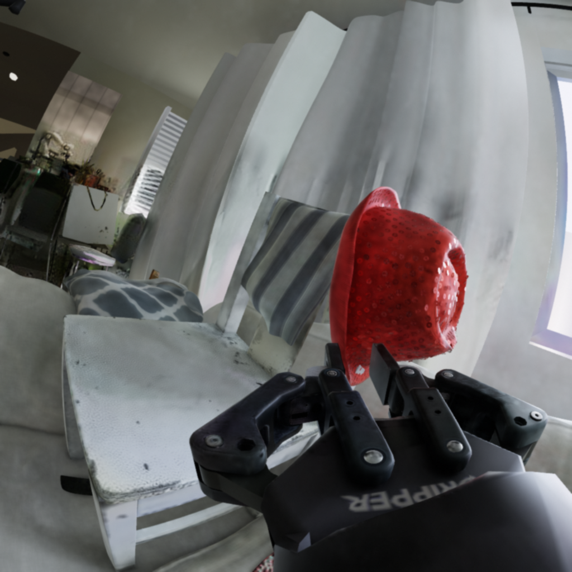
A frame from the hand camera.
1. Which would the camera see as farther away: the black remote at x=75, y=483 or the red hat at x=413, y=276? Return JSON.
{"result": "black remote"}
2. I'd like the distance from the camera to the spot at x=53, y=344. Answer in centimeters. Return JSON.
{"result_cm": 40.7}
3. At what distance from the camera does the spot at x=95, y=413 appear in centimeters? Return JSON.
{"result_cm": 18.6}
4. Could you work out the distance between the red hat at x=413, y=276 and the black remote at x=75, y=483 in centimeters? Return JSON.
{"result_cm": 54.0}
